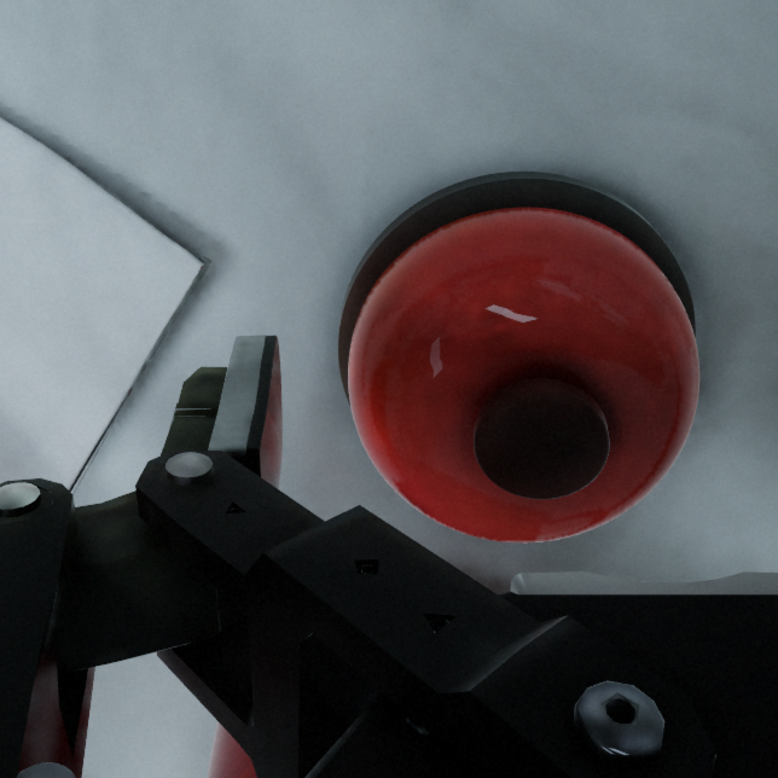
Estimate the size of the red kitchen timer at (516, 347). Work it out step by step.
Real size ~ 6.9 cm
Endpoints: (502, 172), (533, 542)
Size in pixels = sqrt((533 - 502)**2 + (542 - 172)**2) = 371 px
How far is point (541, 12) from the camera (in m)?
0.182
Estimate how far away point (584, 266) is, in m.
0.168
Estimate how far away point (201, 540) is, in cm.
10.3
